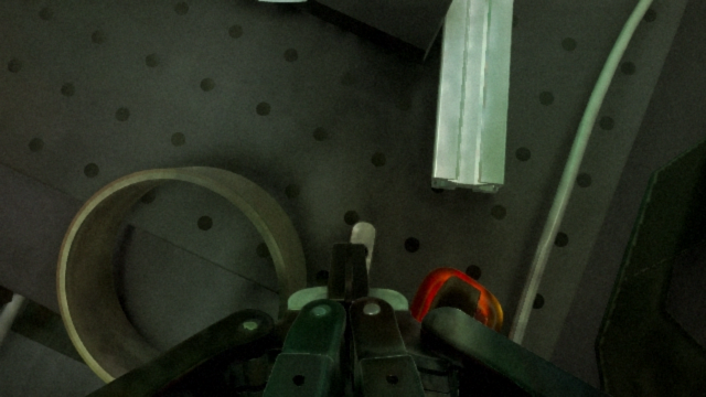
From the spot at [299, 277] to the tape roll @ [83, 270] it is 3in.
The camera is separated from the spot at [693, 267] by 7in.
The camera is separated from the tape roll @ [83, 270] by 7in.
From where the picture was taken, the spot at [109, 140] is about 7in away.
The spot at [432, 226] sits 7in from the camera.
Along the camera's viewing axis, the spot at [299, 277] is 6in out.
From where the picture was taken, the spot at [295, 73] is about 7in away.
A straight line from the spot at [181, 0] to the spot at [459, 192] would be 6in long.
